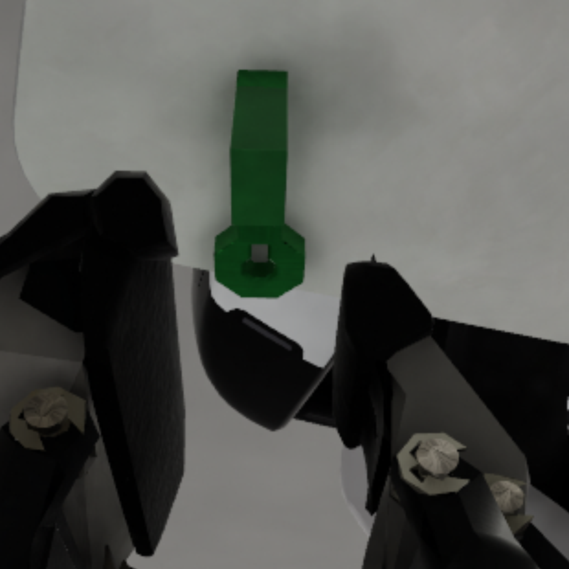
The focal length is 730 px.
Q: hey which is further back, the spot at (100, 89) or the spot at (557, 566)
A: It's the spot at (100, 89).
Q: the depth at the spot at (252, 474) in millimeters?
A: 1769 mm from the camera.
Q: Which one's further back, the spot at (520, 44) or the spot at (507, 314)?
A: The spot at (507, 314), by depth.
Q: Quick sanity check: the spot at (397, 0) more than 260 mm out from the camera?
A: no
